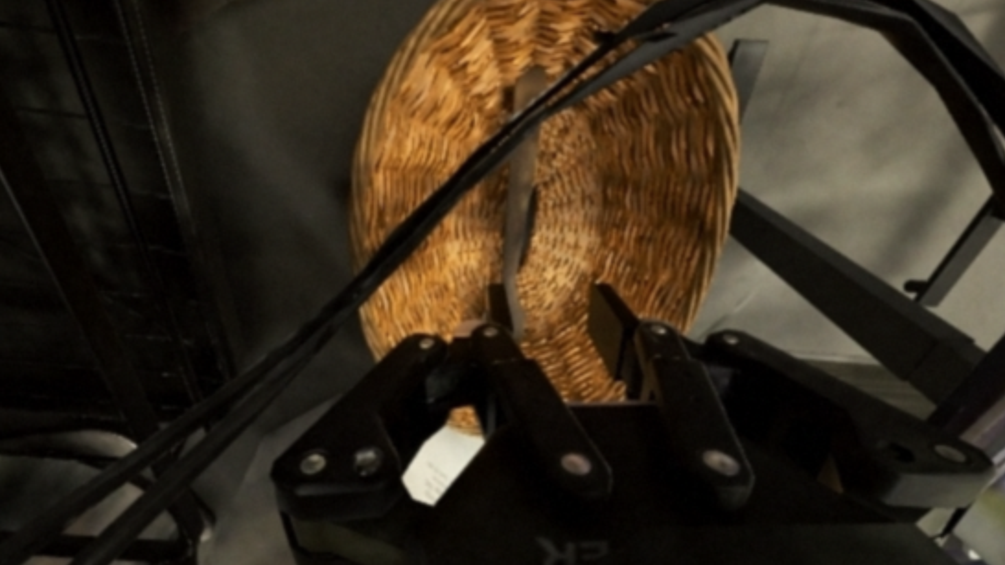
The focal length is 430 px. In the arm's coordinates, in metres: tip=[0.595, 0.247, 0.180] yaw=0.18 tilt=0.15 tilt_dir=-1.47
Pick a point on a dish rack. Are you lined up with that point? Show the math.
Dish rack: pixel (148, 0)
Where the gripper would land: (523, 220)
Offset right in the picture ≈ -0.145 m
Offset up in the picture ≈ 0.097 m
Picture right, in the arm's axes = (cos(yaw), sin(yaw)) = (cos(0.18), sin(0.18)) = (0.984, 0.179)
Picture up, in the arm's axes = (-sin(yaw), cos(yaw)) = (-0.179, 0.984)
Move = offset right × picture right + offset up × picture up = -0.145 × (0.984, 0.179) + 0.097 × (-0.179, 0.984) = (-0.160, 0.069) m
Target = tip + move = (0.595, 0.247) + (-0.160, 0.069) = (0.435, 0.316) m
Distance to move = √((-0.160)² + 0.069²) = 0.174 m
Lined up (within 0.02 m)? 0.174 ≥ 0.02, so no
